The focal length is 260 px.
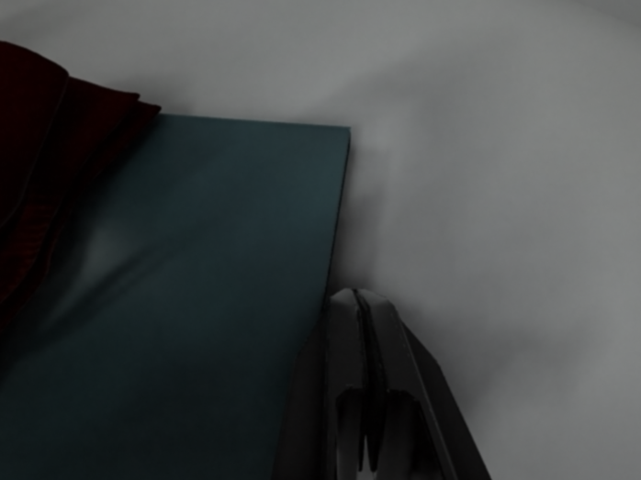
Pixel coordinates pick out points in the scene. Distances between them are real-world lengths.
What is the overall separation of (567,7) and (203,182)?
24.9 cm

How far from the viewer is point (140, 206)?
11.1 centimetres

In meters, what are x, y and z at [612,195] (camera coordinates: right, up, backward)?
(0.129, 0.020, -0.111)

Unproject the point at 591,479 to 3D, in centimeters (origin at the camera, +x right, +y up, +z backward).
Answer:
(8.1, -7.2, -7.6)

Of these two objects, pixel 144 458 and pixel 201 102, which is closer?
pixel 144 458

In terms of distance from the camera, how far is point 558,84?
138 millimetres

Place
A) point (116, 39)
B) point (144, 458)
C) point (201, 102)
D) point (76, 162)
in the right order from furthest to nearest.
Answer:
1. point (116, 39)
2. point (201, 102)
3. point (76, 162)
4. point (144, 458)

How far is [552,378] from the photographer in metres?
0.09

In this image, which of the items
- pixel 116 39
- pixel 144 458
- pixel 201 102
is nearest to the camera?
pixel 144 458

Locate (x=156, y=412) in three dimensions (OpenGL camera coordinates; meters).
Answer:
(-0.049, -0.052, -0.081)

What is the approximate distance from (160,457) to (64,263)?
0.08 m

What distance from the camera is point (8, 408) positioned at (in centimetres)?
8.4

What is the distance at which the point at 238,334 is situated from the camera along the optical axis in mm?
88

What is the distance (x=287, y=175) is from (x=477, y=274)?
0.283 feet

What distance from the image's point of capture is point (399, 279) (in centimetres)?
10.4

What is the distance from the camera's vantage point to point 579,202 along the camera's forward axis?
111mm

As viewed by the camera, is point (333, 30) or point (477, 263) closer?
point (477, 263)

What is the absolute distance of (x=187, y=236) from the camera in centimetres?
10.4

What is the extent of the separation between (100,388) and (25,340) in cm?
3.4

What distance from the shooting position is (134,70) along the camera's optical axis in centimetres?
16.5

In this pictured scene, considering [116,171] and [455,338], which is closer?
[455,338]

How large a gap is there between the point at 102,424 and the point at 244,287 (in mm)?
55

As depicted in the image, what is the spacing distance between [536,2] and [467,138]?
5.22 inches
